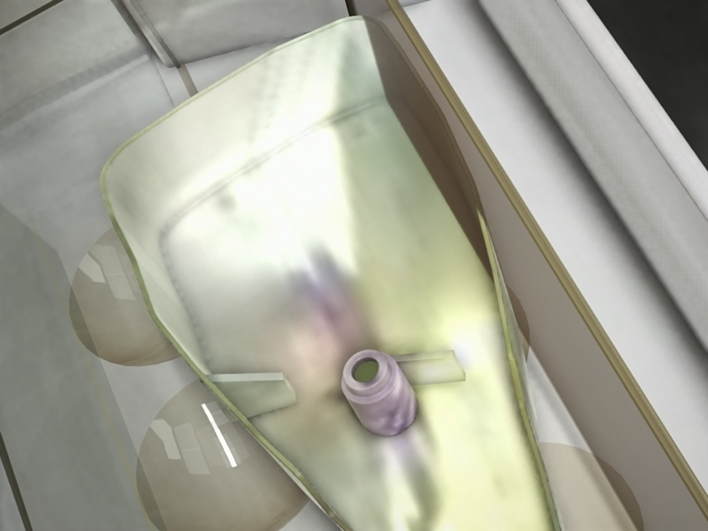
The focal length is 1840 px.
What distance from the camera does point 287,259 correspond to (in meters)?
0.41

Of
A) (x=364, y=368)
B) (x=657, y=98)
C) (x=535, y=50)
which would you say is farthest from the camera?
(x=657, y=98)

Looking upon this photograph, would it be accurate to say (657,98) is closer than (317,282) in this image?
No

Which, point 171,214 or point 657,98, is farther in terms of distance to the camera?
point 657,98

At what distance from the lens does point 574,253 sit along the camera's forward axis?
1.356ft

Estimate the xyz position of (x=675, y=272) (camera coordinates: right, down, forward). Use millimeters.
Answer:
(65, 2, 374)

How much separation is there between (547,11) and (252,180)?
96 mm

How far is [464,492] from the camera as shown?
36.5cm

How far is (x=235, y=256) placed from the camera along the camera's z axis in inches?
16.26

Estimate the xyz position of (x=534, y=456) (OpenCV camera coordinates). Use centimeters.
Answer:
(3.6, 3.8, 36.4)

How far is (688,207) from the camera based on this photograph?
1.037 ft

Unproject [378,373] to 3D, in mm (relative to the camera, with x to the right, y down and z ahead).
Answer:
(5, 22, 367)

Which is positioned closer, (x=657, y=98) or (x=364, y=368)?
(x=364, y=368)

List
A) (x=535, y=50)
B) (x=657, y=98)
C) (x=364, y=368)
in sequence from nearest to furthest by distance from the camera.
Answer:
(x=364, y=368) → (x=535, y=50) → (x=657, y=98)

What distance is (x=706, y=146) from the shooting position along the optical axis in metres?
1.89

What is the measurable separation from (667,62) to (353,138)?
158.5 centimetres

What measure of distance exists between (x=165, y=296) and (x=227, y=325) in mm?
16

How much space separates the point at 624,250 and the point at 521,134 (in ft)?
0.14

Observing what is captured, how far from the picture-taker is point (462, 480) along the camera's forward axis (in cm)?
36.7

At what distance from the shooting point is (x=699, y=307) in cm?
36.5

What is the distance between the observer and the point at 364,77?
42.0 centimetres

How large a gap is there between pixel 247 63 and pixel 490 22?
0.08 meters

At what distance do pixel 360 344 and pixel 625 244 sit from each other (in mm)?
66
